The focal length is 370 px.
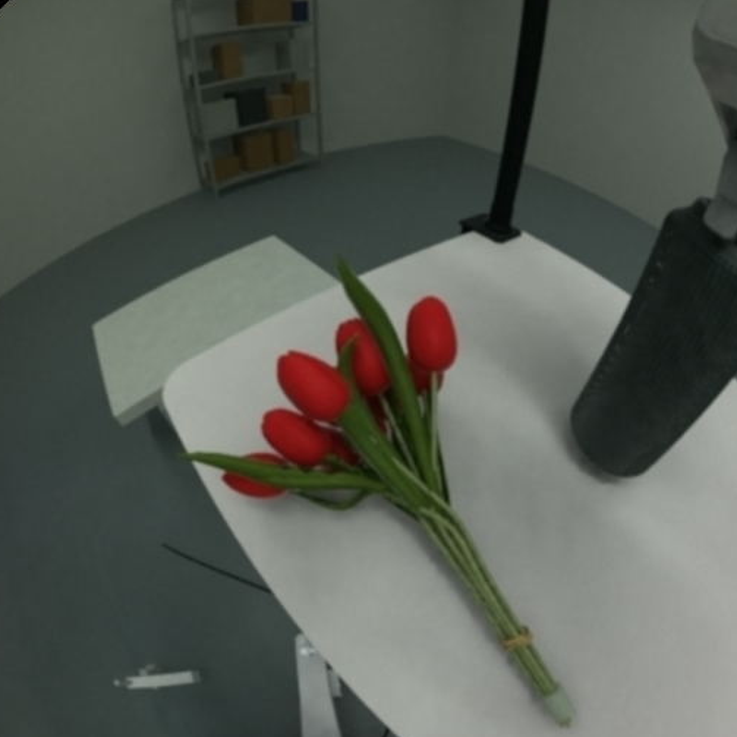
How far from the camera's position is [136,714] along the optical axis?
546 millimetres

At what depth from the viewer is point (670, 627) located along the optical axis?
0.172 metres

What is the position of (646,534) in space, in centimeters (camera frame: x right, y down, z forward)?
(23.7, 13.7, 23.1)

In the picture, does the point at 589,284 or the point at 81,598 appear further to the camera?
the point at 81,598

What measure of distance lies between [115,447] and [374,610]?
131.7 cm

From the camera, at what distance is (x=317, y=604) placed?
8.40 inches

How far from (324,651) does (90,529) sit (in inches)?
47.27

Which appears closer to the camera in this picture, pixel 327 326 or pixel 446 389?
pixel 446 389

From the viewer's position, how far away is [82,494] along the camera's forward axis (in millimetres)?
993

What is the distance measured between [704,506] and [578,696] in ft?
0.734

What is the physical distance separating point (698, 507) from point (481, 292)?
0.351 meters

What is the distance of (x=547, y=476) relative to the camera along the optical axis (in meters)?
0.275

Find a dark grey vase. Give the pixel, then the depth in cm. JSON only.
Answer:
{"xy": [699, 276], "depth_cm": 13.5}

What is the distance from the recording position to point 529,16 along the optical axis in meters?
0.292

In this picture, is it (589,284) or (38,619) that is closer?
(589,284)

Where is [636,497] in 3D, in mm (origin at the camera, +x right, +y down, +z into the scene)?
(237, 110, 255)

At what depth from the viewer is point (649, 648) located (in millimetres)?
166

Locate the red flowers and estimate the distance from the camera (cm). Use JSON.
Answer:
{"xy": [368, 457], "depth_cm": 21.0}

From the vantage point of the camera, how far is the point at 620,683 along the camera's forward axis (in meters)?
0.153
